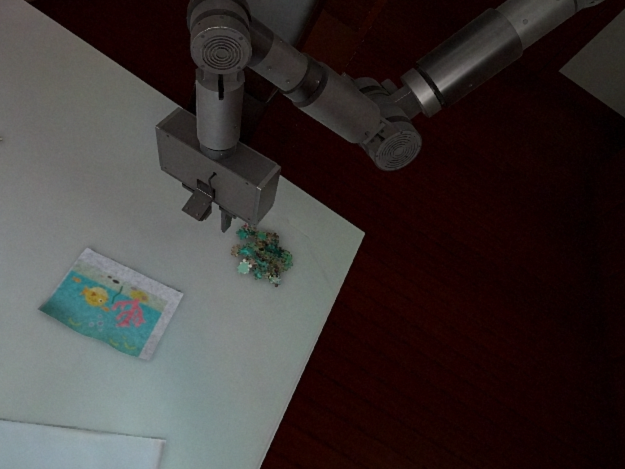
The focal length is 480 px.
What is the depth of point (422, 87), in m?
0.672
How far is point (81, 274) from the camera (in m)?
0.622
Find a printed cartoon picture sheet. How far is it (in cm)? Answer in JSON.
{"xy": [141, 314], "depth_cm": 62.6}
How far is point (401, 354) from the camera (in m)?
1.691
